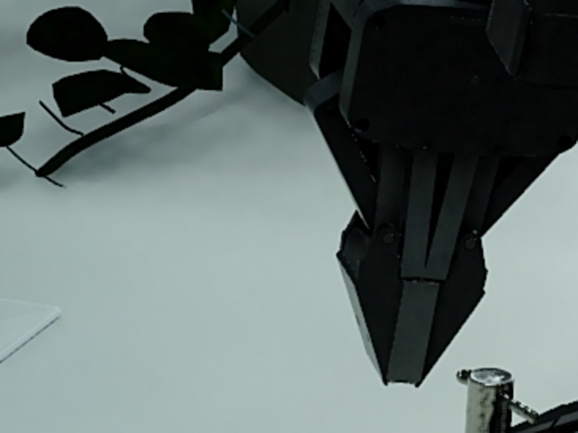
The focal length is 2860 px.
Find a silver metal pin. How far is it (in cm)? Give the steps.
Position in the image: (480, 430)
Edges: (466, 416), (511, 419)
Size in the image = sqrt((511 - 466)^2 + (419 - 416)^2) = 45 px
Physical size: about 1.3 cm
Distance from the camera = focal length * physical size / size in the image = 2860 * 1.3 / 45 = 82.6 cm
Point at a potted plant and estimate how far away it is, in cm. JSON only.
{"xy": [65, 32], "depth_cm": 145.3}
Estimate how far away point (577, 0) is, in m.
0.790
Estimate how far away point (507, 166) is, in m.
0.943
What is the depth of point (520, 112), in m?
0.910
